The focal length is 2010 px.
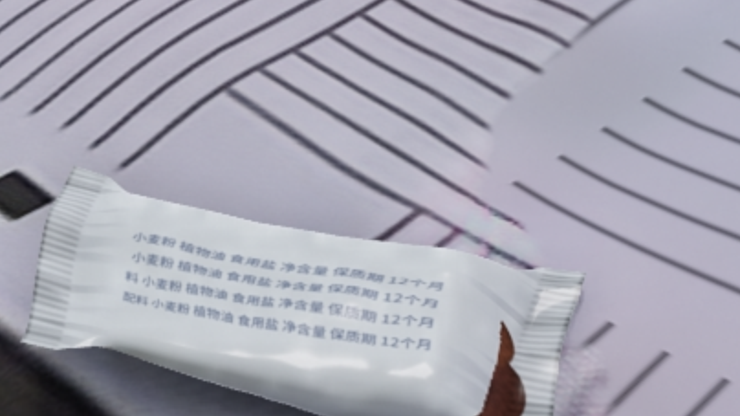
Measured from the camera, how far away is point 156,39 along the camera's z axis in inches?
17.59

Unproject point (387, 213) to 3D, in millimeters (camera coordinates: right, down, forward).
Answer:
(3, 1, 395)

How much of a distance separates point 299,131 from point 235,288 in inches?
2.61

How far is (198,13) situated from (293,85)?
0.036 metres

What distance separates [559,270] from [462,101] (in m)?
0.064

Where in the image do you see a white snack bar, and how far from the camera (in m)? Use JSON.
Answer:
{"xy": [314, 339], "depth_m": 0.350}

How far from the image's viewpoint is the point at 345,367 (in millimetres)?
345

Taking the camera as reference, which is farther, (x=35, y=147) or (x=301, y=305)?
(x=35, y=147)

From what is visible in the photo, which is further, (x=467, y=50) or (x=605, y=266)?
(x=467, y=50)

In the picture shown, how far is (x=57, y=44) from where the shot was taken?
454mm

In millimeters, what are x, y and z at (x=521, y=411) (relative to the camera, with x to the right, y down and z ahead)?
(26, 35, 349)

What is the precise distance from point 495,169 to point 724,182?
46mm

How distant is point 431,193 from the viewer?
0.400 meters

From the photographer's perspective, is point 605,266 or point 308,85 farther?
point 308,85

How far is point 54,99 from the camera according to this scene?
1.444 ft

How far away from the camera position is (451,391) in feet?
1.124

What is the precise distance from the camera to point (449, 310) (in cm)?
35.5

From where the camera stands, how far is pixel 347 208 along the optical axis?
398 millimetres
